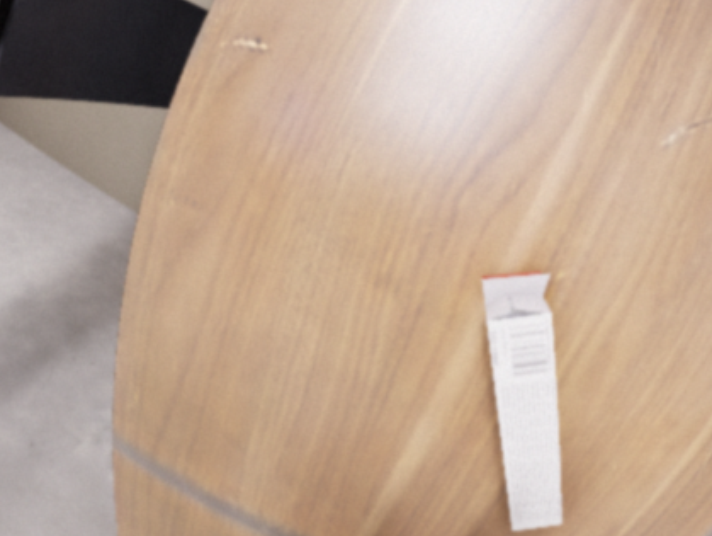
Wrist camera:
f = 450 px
**Question:** I'd like the distance from the camera to pixel (323, 9). Answer in millimetres.
**Answer:** 214

**Question:** I'd like the distance from the camera to pixel (401, 159). Answer in millimetres.
**Answer:** 222

**Question:** I'd like the distance from the camera to pixel (544, 123). Answer in millimetres.
**Answer:** 200

**Question:** I'd like the distance from the camera to pixel (629, 85). Answer in millimetres.
**Answer:** 183

**Question:** I'd like the distance from the camera to pixel (33, 16). Answer in millimetres.
**Answer:** 294

